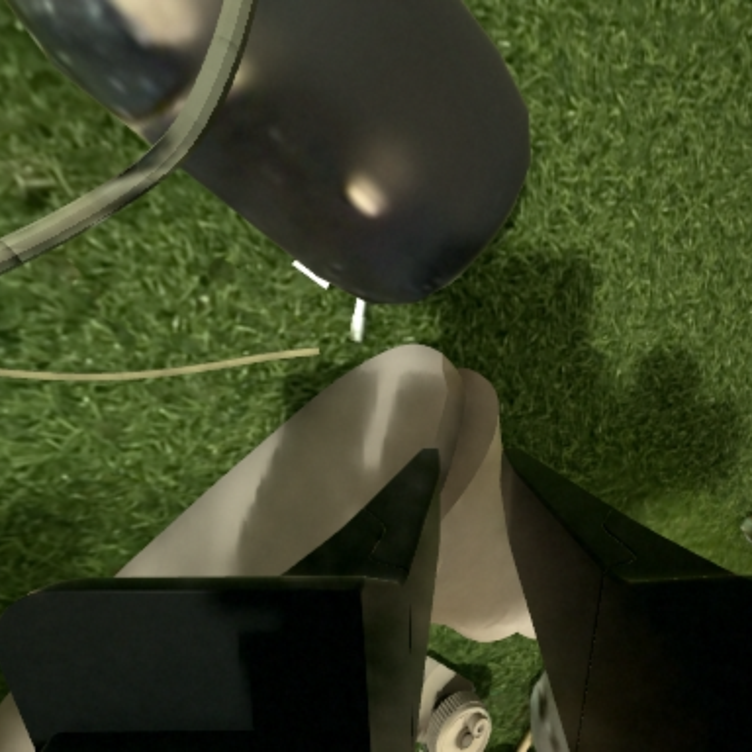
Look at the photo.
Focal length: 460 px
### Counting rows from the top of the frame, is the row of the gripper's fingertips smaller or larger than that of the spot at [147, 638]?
The row number is smaller for the gripper's fingertips.

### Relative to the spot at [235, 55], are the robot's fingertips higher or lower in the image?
In the image, the robot's fingertips appear lower than the spot at [235, 55].

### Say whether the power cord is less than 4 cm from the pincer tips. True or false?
false

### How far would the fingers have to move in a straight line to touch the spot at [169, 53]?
About 12.9 cm.

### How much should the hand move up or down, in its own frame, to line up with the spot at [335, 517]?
3.1 cm down in the wrist view.

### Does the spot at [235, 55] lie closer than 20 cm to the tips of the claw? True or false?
true

